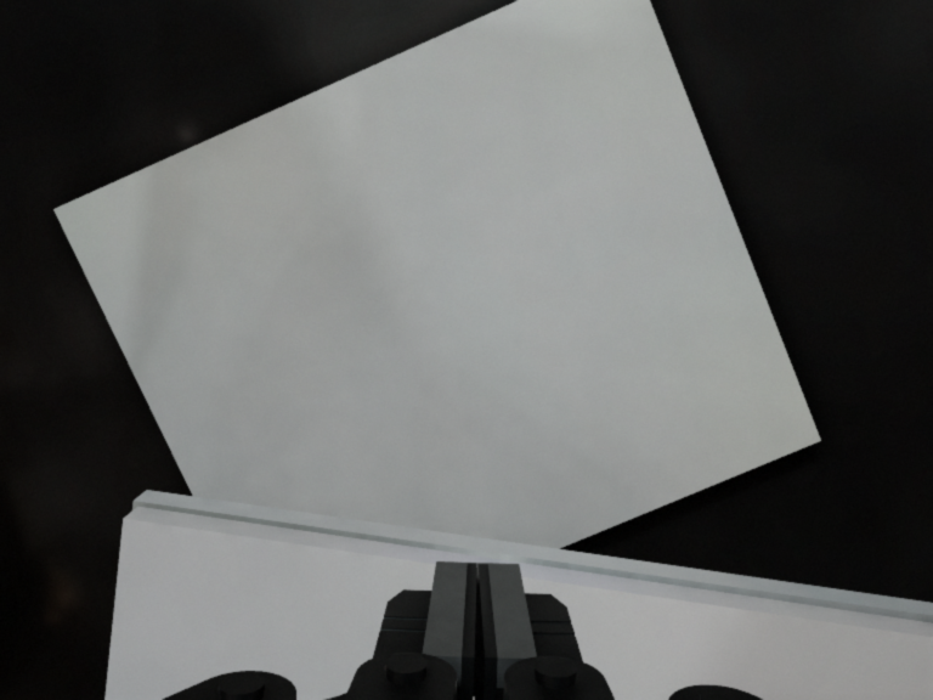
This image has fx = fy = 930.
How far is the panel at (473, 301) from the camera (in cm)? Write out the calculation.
True size ≈ 27.8 cm
Opposite edges: (161, 430), (726, 197)
Apparent size = √((726 - 161)² + (430 - 197)²) = 611 px
Distance = focal length × true size / apparent size = 930 × 27.8 / 611 = 42.3 cm
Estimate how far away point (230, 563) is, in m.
0.285
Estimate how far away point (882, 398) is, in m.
0.442
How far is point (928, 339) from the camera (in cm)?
43.8
